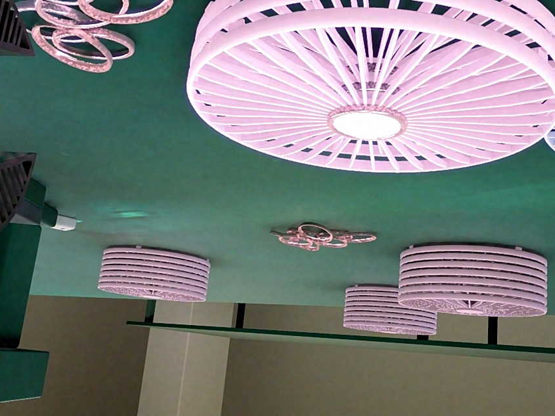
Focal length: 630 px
Camera-to-pink fan grille at (440, 110) range?
Approx. 0.230 m.
What's the straight distance from the pink fan grille at (440, 110) over to the pink ring at (94, 69)?
Approx. 0.141 m.
Of the point at (443, 170) and the point at (425, 129), which is a longer way from the camera?
The point at (443, 170).
What depth would a depth sensor at the camera report for the pink ring at (94, 69)?
Approx. 0.262 m.
What distance separates the point at (494, 303) from the camera?
Approx. 0.554 m.
How much more remote from the camera is the point at (235, 266) than the point at (228, 135)?
Approx. 0.595 m.
